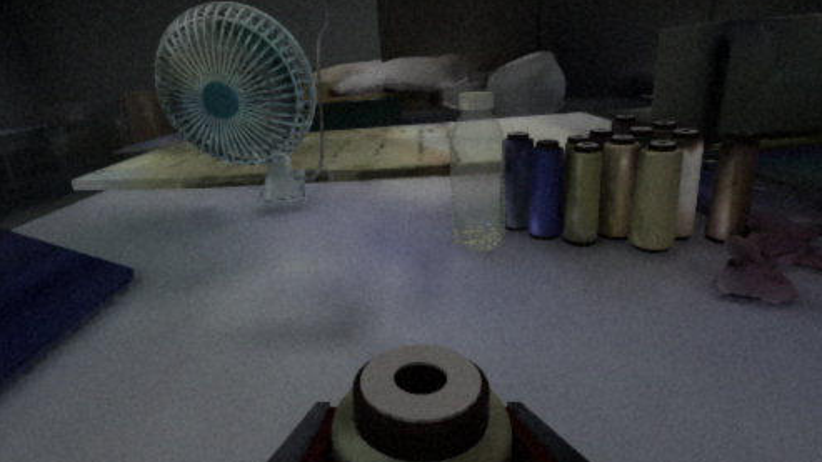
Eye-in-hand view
Q: Gripper needs to go left or right to reach the clear plastic bottle @ [479, 224]?
A: right
Q: Along the line the hand is pointing, how far ahead of the fingertips does the clear plastic bottle @ [479, 224] lie (cm)? Digits only.
A: 40.5
Q: In image space from the wrist cam, does the gripper go up or down toward the clear plastic bottle @ [479, 224]?
A: up
